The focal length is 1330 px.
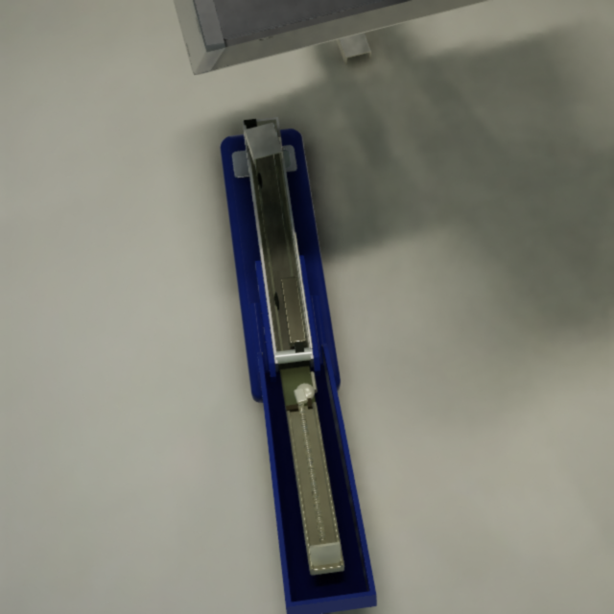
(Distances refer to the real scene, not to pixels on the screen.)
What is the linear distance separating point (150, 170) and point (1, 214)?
0.218 ft

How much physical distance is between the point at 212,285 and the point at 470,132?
13.4 cm

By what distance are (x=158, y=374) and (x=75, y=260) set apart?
0.064m

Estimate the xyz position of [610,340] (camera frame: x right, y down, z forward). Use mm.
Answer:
(124, 14, 543)

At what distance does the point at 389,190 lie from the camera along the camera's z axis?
1.879 ft

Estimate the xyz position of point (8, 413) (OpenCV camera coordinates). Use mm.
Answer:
(-120, 43, 532)

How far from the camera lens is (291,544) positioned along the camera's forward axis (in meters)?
0.474

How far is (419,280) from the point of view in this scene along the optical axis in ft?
1.821

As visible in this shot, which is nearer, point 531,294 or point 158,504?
point 158,504

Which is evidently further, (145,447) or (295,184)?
(295,184)

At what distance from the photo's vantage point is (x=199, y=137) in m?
0.584

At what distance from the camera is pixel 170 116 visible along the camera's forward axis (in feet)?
1.932

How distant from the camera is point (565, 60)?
0.599 meters

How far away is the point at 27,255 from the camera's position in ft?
1.842

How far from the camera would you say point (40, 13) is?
24.10 inches

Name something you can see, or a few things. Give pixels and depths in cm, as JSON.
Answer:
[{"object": "blue stapler", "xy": [308, 388], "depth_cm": 50.4}, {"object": "grey staple strip", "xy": [264, 142], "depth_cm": 53.8}]

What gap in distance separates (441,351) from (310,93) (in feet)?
0.445

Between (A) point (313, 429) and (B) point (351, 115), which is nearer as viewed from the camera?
(A) point (313, 429)
